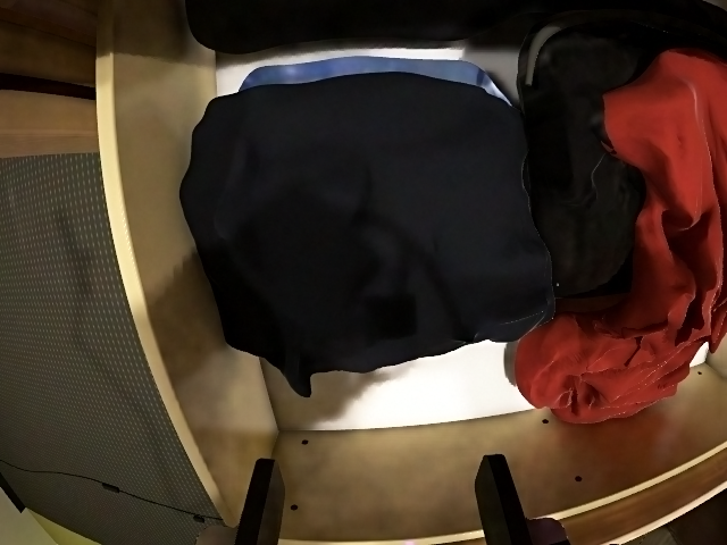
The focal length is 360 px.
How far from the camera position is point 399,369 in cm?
32.4

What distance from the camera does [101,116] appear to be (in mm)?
131

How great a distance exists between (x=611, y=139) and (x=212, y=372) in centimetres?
29.7

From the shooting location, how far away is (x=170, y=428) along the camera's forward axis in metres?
1.075

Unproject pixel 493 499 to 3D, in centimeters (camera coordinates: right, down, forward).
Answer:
(4.0, 7.0, 9.1)

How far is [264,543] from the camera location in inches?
3.13

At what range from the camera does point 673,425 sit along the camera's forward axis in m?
0.253

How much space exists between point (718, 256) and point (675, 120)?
10.8 centimetres

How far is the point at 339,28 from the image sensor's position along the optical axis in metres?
0.189

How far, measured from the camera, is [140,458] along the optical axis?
3.754ft

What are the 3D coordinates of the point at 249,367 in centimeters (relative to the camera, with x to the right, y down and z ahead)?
(-10.1, 8.4, 29.7)

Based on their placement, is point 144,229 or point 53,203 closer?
point 144,229

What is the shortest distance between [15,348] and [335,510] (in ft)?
5.646

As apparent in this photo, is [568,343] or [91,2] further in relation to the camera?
[568,343]

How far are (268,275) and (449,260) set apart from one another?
113mm

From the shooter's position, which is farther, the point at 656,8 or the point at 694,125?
the point at 656,8

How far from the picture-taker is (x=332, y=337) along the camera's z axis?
0.782 feet
